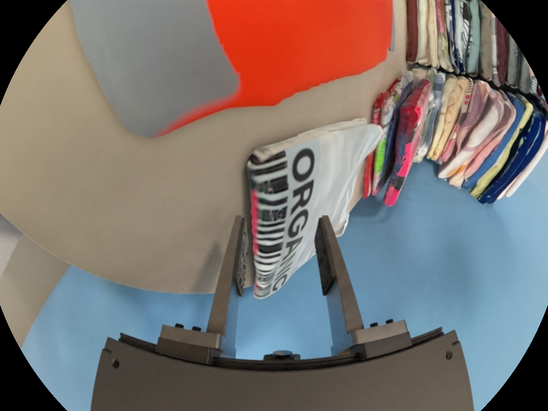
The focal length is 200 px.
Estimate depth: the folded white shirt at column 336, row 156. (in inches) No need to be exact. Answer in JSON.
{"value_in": 8}
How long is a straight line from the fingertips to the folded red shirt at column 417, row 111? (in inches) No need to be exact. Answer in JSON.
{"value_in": 12}
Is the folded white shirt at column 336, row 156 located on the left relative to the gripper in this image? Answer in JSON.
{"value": false}
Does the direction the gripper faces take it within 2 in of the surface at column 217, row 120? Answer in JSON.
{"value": false}
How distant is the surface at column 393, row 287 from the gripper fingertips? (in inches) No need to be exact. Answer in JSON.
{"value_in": 14}
